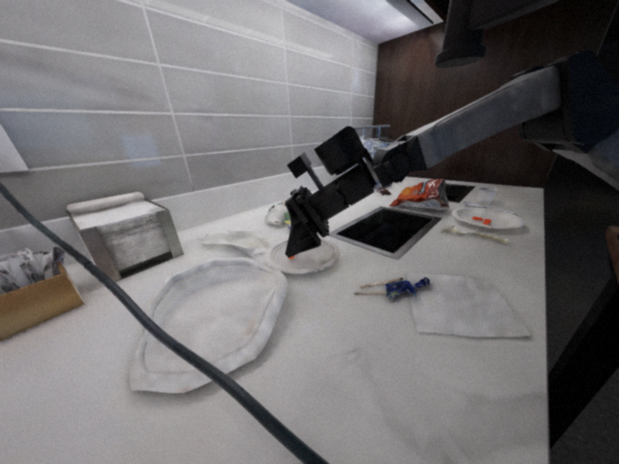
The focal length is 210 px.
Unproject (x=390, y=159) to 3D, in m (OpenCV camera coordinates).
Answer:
(0.124, -0.111, 0.326)

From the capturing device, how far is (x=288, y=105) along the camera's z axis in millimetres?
790

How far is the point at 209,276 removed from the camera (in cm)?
37.0

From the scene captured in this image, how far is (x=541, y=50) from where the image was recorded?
0.731 m

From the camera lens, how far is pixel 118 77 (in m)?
0.467

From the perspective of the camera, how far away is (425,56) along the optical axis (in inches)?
37.48

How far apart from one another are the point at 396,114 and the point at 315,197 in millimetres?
1011

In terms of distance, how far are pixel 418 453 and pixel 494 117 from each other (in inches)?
16.14

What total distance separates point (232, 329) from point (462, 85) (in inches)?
48.02

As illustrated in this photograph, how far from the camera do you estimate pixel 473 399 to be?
200 mm

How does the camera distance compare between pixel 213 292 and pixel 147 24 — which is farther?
pixel 147 24

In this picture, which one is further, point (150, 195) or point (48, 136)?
point (150, 195)

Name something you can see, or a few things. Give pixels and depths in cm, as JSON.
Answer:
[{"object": "white plate", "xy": [510, 223], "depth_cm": 53.7}, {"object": "napkin dispenser", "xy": [115, 225], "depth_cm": 38.6}, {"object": "white paper napkin", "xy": [454, 316], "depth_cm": 28.4}, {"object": "orange packet", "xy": [433, 200], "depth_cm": 62.7}]

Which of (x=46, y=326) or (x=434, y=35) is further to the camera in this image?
(x=434, y=35)

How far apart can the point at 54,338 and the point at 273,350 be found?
30.3 cm

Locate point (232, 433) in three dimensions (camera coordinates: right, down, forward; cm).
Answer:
(-6.7, 17.6, 18.6)

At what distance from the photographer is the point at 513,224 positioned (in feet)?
1.722

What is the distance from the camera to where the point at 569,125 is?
29.0 cm
